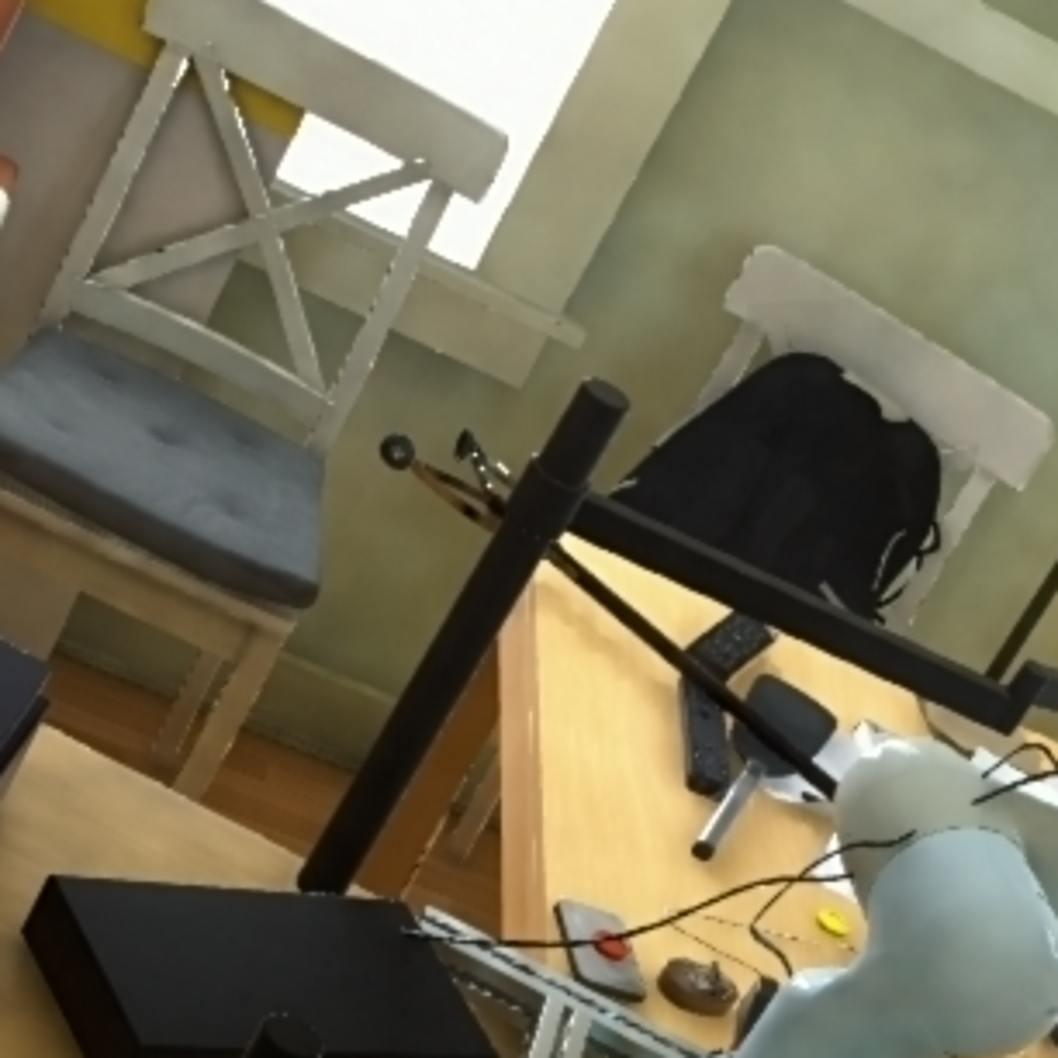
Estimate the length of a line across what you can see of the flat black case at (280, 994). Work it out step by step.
Real span ~ 29.5 cm
Edges: (48, 989), (462, 998)
Apparent span = sqrt((462 - 48)**2 + (998 - 989)**2) = 414 px
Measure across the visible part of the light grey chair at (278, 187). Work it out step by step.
Real span ~ 41.7 cm
Edges: (199, 366), (344, 38)
Apparent span = sqrt((344 - 199)**2 + (366 - 38)**2) = 359 px
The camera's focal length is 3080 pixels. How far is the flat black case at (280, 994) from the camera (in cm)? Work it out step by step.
Distance = focal length * real span / apparent span = 3080 * 29.5 / 414 = 219.5 cm
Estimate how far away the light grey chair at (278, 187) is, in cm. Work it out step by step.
Distance = focal length * real span / apparent span = 3080 * 41.7 / 359 = 357.8 cm
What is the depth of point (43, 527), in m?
3.28
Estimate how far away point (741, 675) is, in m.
3.11
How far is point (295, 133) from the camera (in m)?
3.57
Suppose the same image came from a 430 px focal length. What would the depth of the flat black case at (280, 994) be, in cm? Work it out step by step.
Distance = focal length * real span / apparent span = 430 * 29.5 / 414 = 30.6 cm
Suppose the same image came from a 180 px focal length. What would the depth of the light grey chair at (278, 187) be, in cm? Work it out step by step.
Distance = focal length * real span / apparent span = 180 * 41.7 / 359 = 20.9 cm
